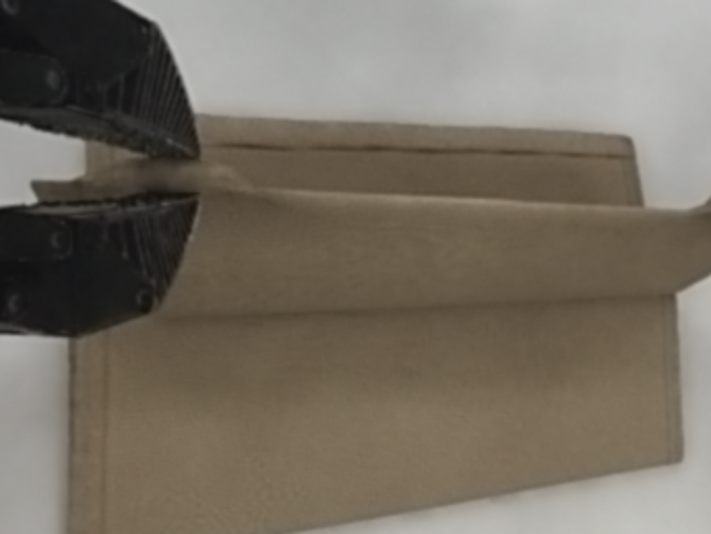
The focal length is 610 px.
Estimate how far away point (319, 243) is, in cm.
23.8
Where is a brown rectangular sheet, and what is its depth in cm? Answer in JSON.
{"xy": [443, 265], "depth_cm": 27.8}
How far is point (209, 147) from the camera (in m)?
0.31
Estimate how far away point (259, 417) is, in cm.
28.9
